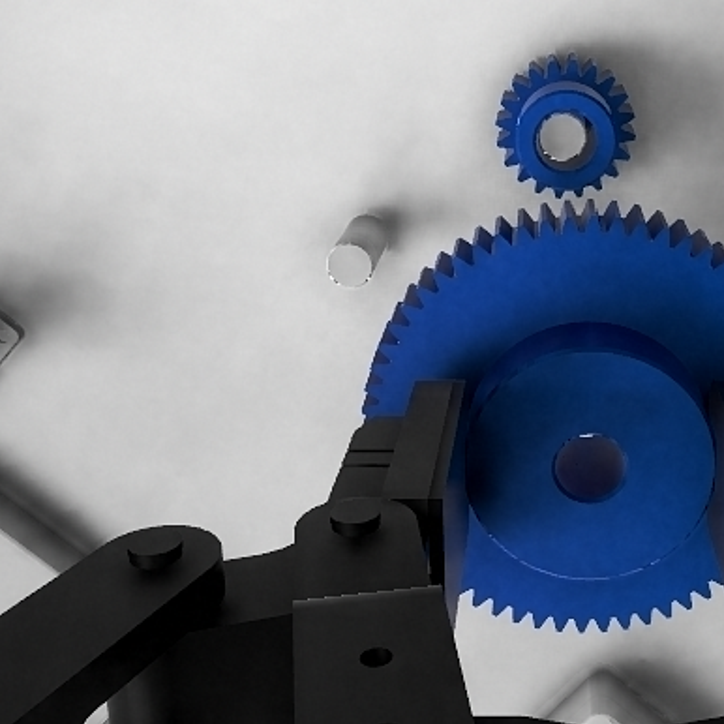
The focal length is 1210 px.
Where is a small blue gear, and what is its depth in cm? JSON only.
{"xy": [604, 149], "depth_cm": 18.6}
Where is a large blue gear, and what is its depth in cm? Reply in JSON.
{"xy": [621, 374], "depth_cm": 15.5}
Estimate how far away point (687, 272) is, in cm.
16.2
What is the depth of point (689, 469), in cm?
15.8
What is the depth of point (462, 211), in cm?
21.0
